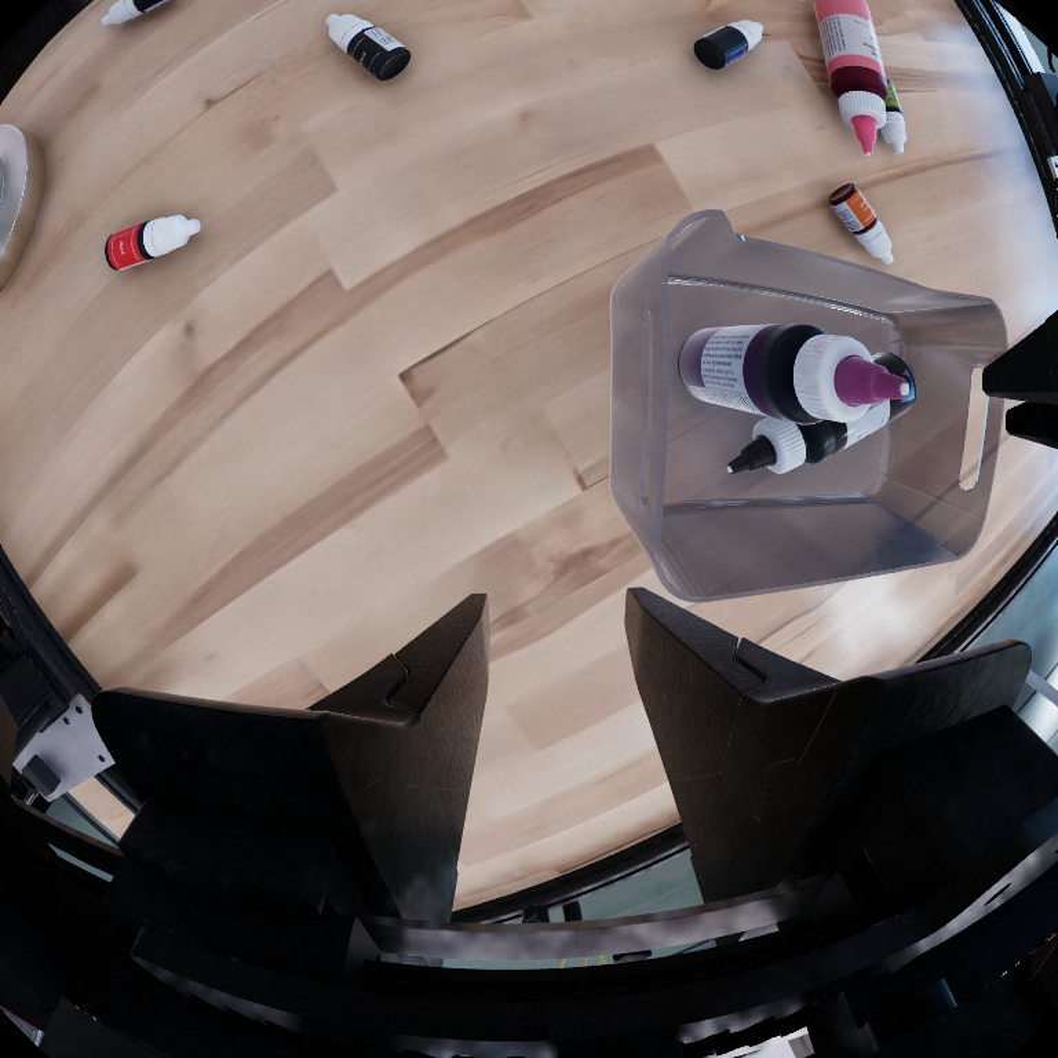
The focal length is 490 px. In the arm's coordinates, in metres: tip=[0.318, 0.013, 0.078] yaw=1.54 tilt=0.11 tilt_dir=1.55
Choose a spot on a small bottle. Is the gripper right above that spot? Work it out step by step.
Small bottle: at (726, 50)
Going straight down, the gripper lands at: (508, 482)
Gap right in the image ≈ 0.108 m
Gap up in the image ≈ 0.220 m
Image right, in the arm's axes = (cos(yaw), sin(yaw)) = (cos(1.54), sin(1.54)) = (0.031, 1.000)
Image up, in the arm's axes = (-sin(yaw), cos(yaw)) = (-1.000, 0.031)
Move = gap right * image right + gap up * image up = 0.108 * (0.031, 1.000) + 0.220 * (-1.000, 0.031) = (-0.217, 0.115) m
Goal = tip + move = (0.318, 0.013) + (-0.217, 0.115) = (0.101, 0.128) m
Length of the move = sqrt((-0.217)^2 + 0.115^2) = 0.246 m
Lined up (within 0.02 m)? 0.246 >= 0.02, so no
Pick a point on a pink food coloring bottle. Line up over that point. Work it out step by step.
Pink food coloring bottle: at (841, 76)
Going straight down, the gripper lands at: (508, 482)
Gap right in the image ≈ 0.182 m
Gap up in the image ≈ 0.231 m
Image right, in the arm's axes = (cos(yaw), sin(yaw)) = (cos(1.54), sin(1.54)) = (0.031, 1.000)
Image up, in the arm's axes = (-sin(yaw), cos(yaw)) = (-1.000, 0.031)
Move = gap right * image right + gap up * image up = 0.182 * (0.031, 1.000) + 0.231 * (-1.000, 0.031) = (-0.225, 0.189) m
Goal = tip + move = (0.318, 0.013) + (-0.225, 0.189) = (0.093, 0.202) m
Length of the move = sqrt((-0.225)^2 + 0.189^2) = 0.294 m
Lined up already (within 0.02 m)? 0.294 >= 0.02, so no
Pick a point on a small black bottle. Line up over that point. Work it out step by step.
Small black bottle: at (382, 57)
Going straight down, the gripper lands at: (508, 482)
Gap right in the image ≈ -0.050 m
Gap up in the image ≈ 0.197 m
Image right, in the arm's axes = (cos(yaw), sin(yaw)) = (cos(1.54), sin(1.54)) = (0.031, 1.000)
Image up, in the arm's axes = (-sin(yaw), cos(yaw)) = (-1.000, 0.031)
Move = gap right * image right + gap up * image up = -0.050 * (0.031, 1.000) + 0.197 * (-1.000, 0.031) = (-0.199, -0.044) m
Goal = tip + move = (0.318, 0.013) + (-0.199, -0.044) = (0.119, -0.031) m
Length of the move = sqrt((-0.199)^2 + (-0.044)^2) = 0.204 m
Lined up already (within 0.02 m)? 0.204 >= 0.02, so no
